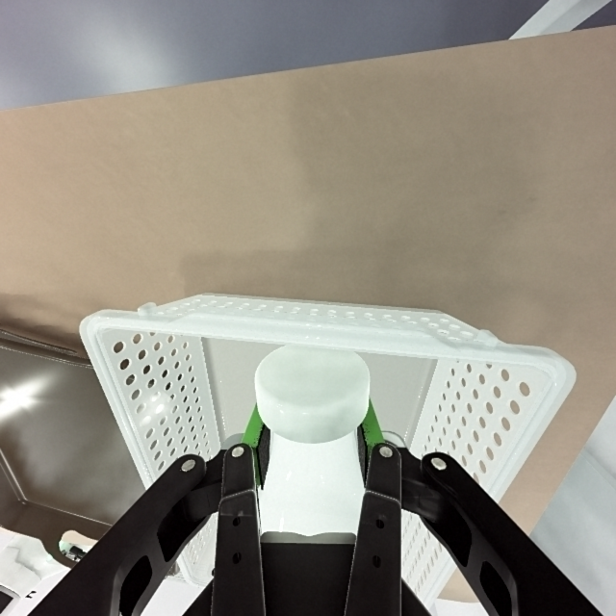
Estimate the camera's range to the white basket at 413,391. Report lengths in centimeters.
19 centimeters.
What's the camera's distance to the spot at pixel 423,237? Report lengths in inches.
6 inches.
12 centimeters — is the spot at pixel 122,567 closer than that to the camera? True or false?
True.
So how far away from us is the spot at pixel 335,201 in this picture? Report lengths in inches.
6 inches.
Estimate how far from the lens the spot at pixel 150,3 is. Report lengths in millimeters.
761 millimeters.
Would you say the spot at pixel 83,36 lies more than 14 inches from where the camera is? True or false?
True.
